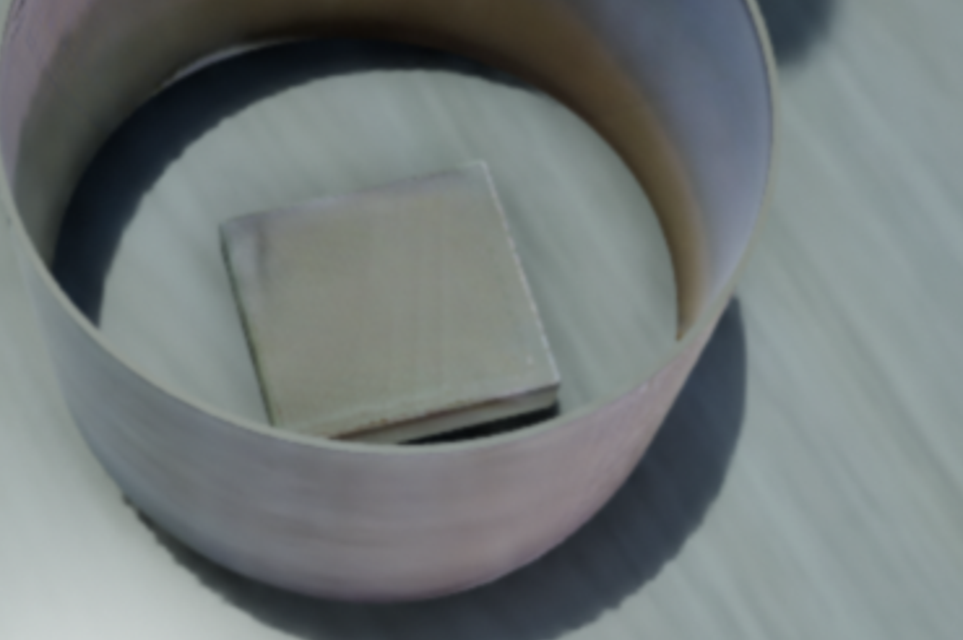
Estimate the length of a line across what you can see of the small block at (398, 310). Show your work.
Real size ≈ 4.9 cm
Opposite edges: (247, 346), (525, 280)
Size in pixels = √((525 − 247)² + (346 − 280)²) = 286 px
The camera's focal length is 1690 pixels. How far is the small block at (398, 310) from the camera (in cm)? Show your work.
Distance from the camera = focal length × real size / size in pixels = 1690 × 4.9 / 286 = 29.0 cm
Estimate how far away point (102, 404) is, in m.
0.248
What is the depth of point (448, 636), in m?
0.279
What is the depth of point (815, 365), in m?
0.297
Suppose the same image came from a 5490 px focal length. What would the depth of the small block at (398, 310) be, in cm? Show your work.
Distance from the camera = focal length × real size / size in pixels = 5490 × 4.9 / 286 = 94.1 cm
